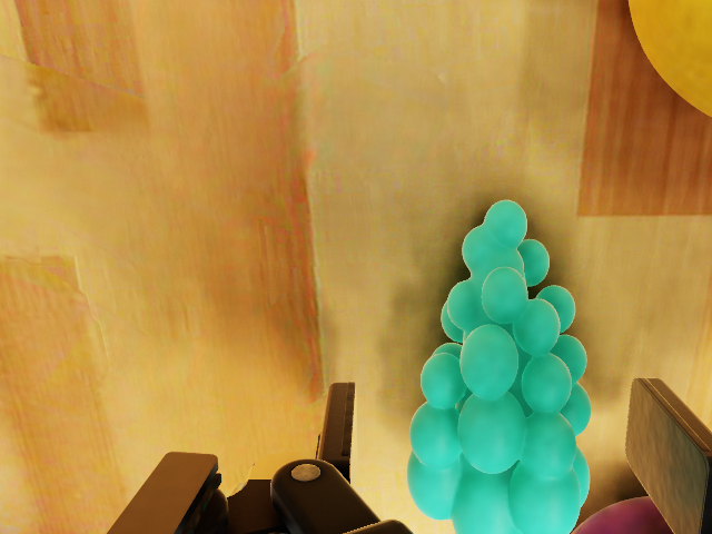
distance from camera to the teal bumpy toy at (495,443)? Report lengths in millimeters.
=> I'd say 141 mm.
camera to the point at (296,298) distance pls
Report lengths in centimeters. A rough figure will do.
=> The point at (296,298) sits about 17 cm away.
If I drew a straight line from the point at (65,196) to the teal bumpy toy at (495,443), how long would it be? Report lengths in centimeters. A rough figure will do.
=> Straight line: 11 cm.
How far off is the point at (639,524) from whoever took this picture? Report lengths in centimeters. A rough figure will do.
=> Close to 17 cm.
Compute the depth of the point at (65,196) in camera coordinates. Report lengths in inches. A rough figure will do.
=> Roughly 7 in.
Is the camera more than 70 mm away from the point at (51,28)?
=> Yes
